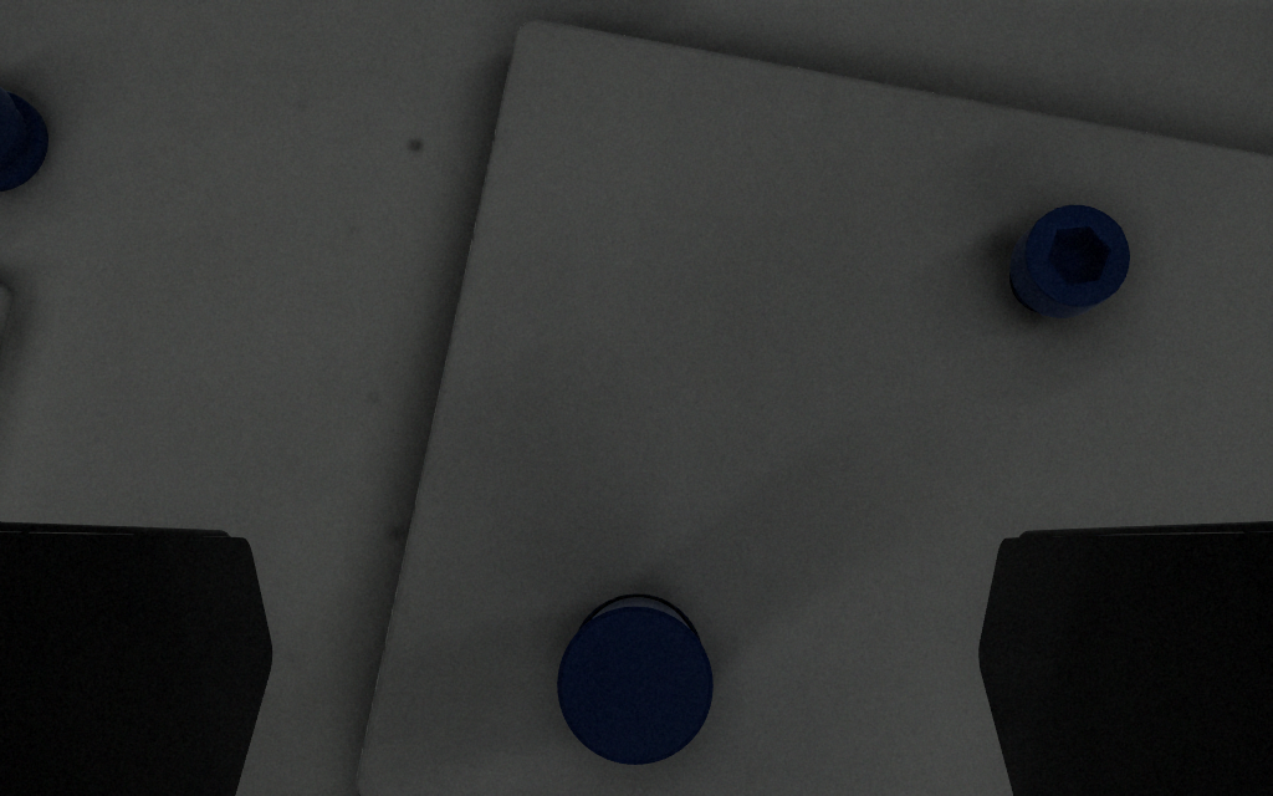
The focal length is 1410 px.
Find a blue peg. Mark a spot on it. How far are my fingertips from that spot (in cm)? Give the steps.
Where the fingertips would meet: at (625, 592), depth ≈ 9.7 cm
Blue peg: at (638, 700), depth ≈ 14.4 cm
Ahead = object depth - fingertip depth = 14.4 - 9.7 = 4.7 cm
Right of the fingertips ≈ 0.1 cm
Down from the fingertips ≈ 1.8 cm
Distance = √(ahead² + right² + down²) = √(4.7² + 0.1² + 1.8²) = 5.0 cm
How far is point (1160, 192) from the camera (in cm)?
18.8
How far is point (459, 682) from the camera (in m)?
0.18
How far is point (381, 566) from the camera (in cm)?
19.5
